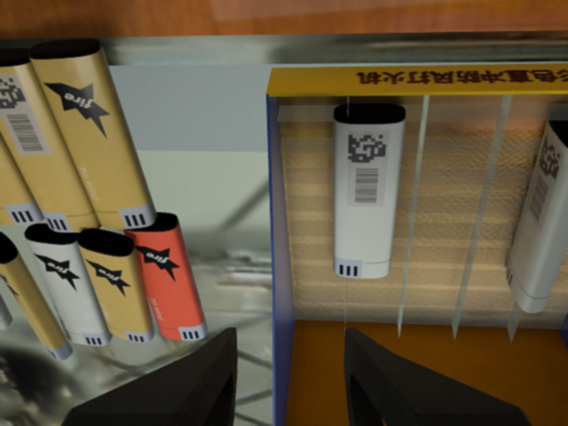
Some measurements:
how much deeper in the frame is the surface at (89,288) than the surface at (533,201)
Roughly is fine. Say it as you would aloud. seven centimetres
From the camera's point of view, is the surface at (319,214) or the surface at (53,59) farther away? the surface at (319,214)
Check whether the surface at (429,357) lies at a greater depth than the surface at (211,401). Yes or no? yes
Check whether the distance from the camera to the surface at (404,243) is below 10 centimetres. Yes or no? no
